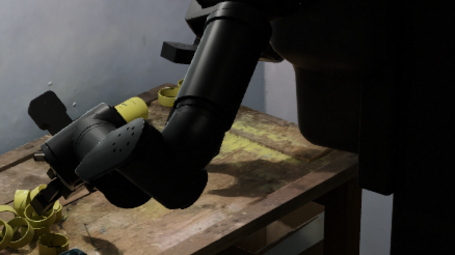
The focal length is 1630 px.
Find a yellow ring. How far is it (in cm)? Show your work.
Pixel: (47, 251)
Opposite edges: (38, 246), (68, 246)
Apparent span = 68 − 38 = 30 px
Real span ≈ 5.0 cm
Depth = focal length × real span / apparent span = 1630 × 5.0 / 30 = 271.7 cm
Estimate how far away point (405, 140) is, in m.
2.405
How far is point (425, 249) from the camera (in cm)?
244.8
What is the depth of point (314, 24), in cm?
237.7
